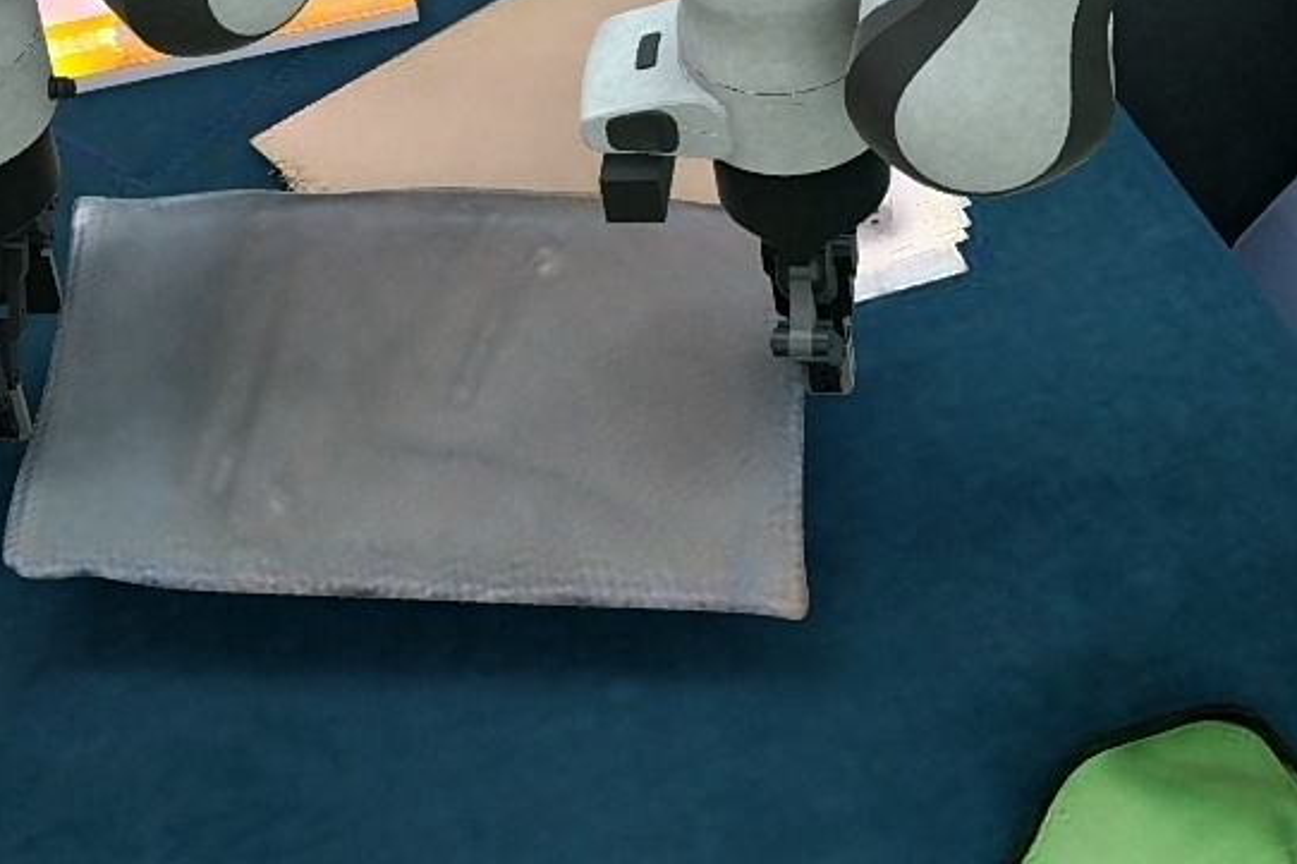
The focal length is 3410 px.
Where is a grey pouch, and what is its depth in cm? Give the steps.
Pixel: (539, 386)
Opposite edges: (48, 374), (803, 410)
Apparent span = sqrt((803 - 48)^2 + (410 - 374)^2) = 756 px
Real span ≈ 34.6 cm
Distance = focal length * real span / apparent span = 3410 * 34.6 / 756 = 156.1 cm
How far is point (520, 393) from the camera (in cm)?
153.0
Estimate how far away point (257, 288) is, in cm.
157.4
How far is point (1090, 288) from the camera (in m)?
1.637
